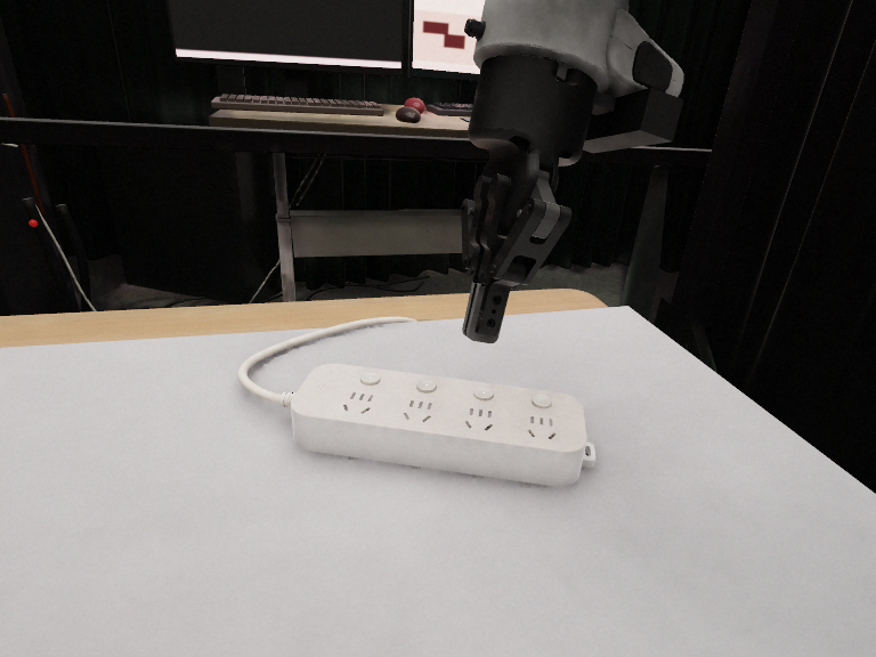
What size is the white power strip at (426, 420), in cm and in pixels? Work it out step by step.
Real span ≈ 22.1 cm
Opposite edges: (280, 399), (593, 444)
Span in the image = sqrt((593 - 280)^2 + (444 - 399)^2) = 316 px
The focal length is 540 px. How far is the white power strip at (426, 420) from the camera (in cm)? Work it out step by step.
Distance = focal length * real span / span in the image = 540 * 22.1 / 316 = 37.8 cm
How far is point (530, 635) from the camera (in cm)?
26.7
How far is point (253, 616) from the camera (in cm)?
26.6
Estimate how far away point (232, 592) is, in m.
0.28
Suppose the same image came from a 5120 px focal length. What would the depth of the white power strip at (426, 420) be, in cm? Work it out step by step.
Distance = focal length * real span / span in the image = 5120 * 22.1 / 316 = 358.1 cm
